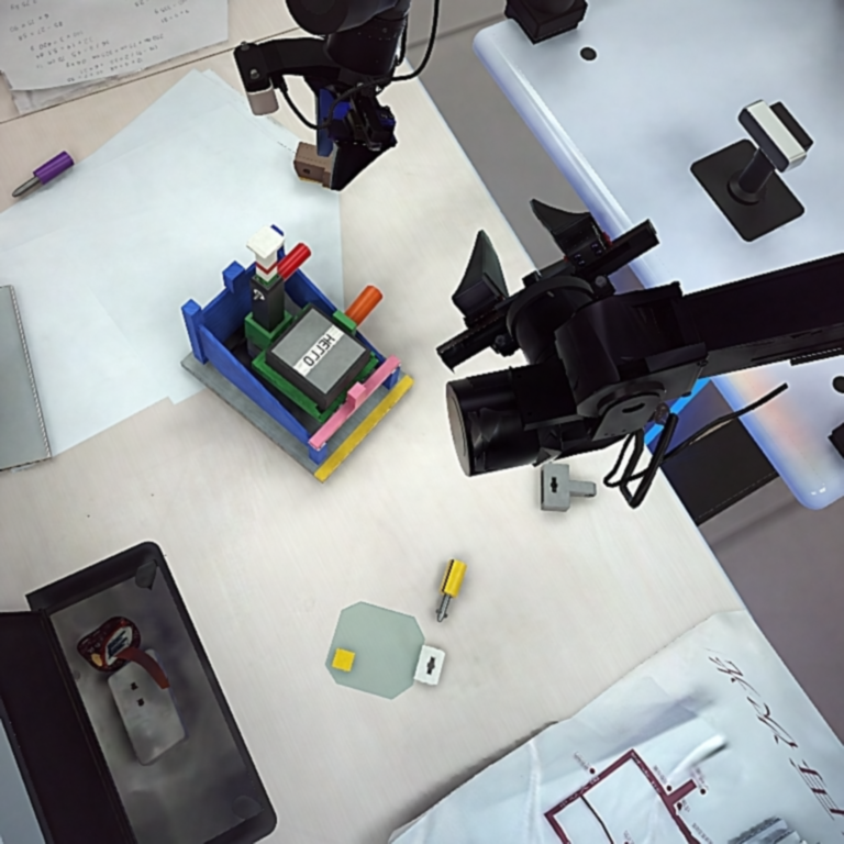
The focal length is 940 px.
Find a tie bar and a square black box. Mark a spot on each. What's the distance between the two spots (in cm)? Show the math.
Tie bar: pixel (363, 395), depth: about 82.4 cm
Square black box: pixel (320, 368), depth: about 81.0 cm
Offset in the image plane: about 4.2 cm
Depth offset = 82.4 - 81.0 = 1.4 cm
Distance = sqrt(offset in the image plane^2 + depth offset^2) = sqrt(4.2^2 + 1.4^2) = 4.4 cm
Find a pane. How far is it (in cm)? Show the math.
Position in the image: (381, 651)
Opposite edges: (333, 638), (440, 669)
Apparent size = sqrt((440 - 333)^2 + (669 - 638)^2) = 111 px
Real size: about 9.6 cm
Distance = focal length * real size / apparent size = 940 * 9.6 / 111 = 81.3 cm
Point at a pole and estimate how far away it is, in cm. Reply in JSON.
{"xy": [267, 267], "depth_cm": 73.4}
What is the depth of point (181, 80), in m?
1.007
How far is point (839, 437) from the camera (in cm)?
91.9
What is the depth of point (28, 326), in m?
0.888
